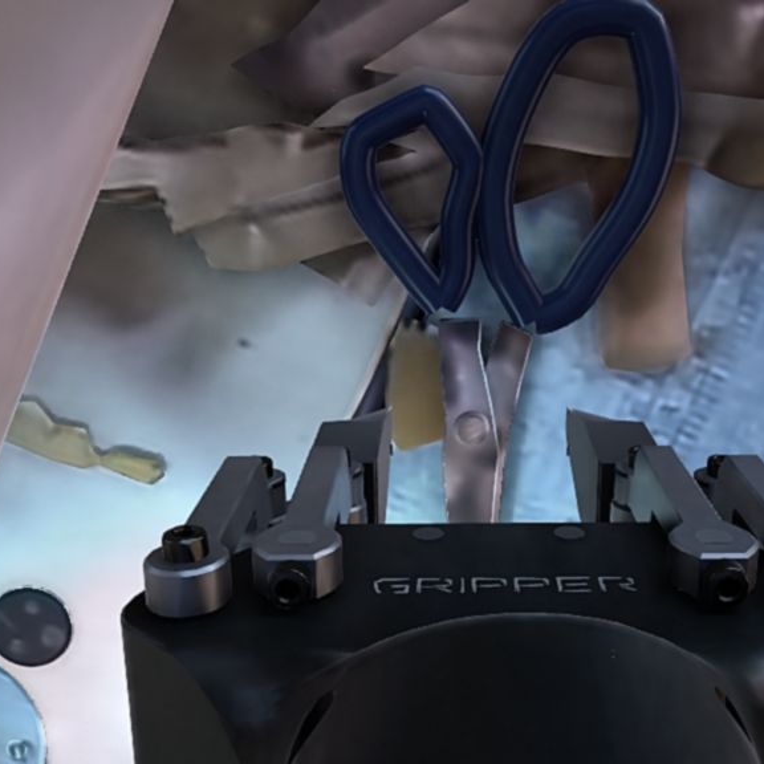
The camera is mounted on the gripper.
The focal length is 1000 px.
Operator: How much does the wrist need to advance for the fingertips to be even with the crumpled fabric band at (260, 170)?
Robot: 3.4 cm.
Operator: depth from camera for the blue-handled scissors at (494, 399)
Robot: 27.2 cm.
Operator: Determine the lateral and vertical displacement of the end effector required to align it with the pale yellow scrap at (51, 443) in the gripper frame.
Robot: Left by 12.0 cm, then down by 2.2 cm.
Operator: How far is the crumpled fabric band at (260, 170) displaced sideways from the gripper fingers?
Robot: Left by 5.4 cm.
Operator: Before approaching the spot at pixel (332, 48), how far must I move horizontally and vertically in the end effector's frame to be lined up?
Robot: Left by 3.7 cm, then up by 8.5 cm.
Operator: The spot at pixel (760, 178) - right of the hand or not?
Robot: Yes.
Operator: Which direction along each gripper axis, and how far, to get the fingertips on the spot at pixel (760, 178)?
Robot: Right by 7.5 cm, then up by 5.3 cm, then forward by 3.8 cm.
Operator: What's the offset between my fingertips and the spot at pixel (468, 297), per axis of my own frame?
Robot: Left by 0.1 cm, then up by 1.9 cm, then forward by 5.3 cm.
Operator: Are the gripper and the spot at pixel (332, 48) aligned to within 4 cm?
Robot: No.
